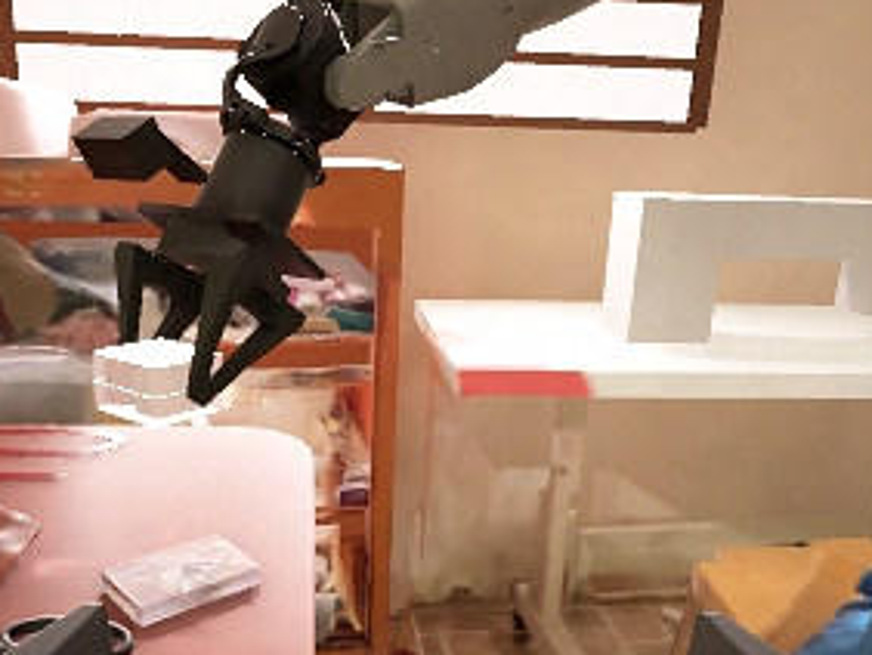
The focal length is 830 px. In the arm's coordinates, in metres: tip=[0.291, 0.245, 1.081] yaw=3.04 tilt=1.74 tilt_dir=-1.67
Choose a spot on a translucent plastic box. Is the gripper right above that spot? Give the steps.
Translucent plastic box: pixel (153, 366)
Spot straight below the gripper: below the picture
Offset right in the picture ~ -0.128 m
Offset up in the picture ~ 0.316 m
Picture right, in the arm's axes = (cos(yaw), sin(yaw)) = (cos(3.04), sin(3.04)) = (-0.995, 0.101)
Picture up, in the arm's axes = (-sin(yaw), cos(yaw)) = (-0.101, -0.995)
Move = offset right * picture right + offset up * picture up = -0.128 * (-0.995, 0.101) + 0.316 * (-0.101, -0.995) = (0.095, -0.327) m
New position = tip + move = (0.291, 0.245) + (0.095, -0.327) = (0.386, -0.082) m
Length of the move = sqrt(0.095**2 + (-0.327)**2) = 0.341 m
Lined up (within 0.02 m)? 0.341 >= 0.02, so no
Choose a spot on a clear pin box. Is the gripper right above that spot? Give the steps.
Clear pin box: pixel (233, 573)
Spot straight below the gripper: below the picture
Offset right in the picture ~ -0.092 m
Offset up in the picture ~ 0.331 m
Picture right, in the arm's axes = (cos(yaw), sin(yaw)) = (cos(3.04), sin(3.04)) = (-0.995, 0.101)
Picture up, in the arm's axes = (-sin(yaw), cos(yaw)) = (-0.101, -0.995)
Move = offset right * picture right + offset up * picture up = -0.092 * (-0.995, 0.101) + 0.331 * (-0.101, -0.995) = (0.058, -0.339) m
New position = tip + move = (0.291, 0.245) + (0.058, -0.339) = (0.349, -0.094) m
Length of the move = sqrt(0.058**2 + (-0.339)**2) = 0.344 m
Lined up (within 0.02 m)? 0.344 >= 0.02, so no
